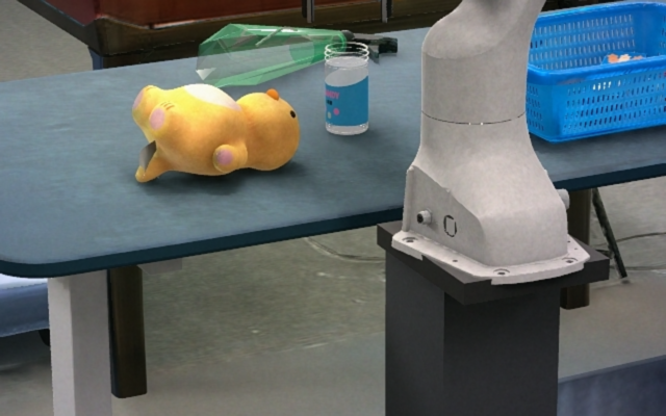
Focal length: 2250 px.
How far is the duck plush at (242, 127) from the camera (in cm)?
268.8
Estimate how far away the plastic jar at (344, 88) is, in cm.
276.1
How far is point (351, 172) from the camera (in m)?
2.685
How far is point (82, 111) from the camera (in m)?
2.935
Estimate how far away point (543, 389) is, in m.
2.437
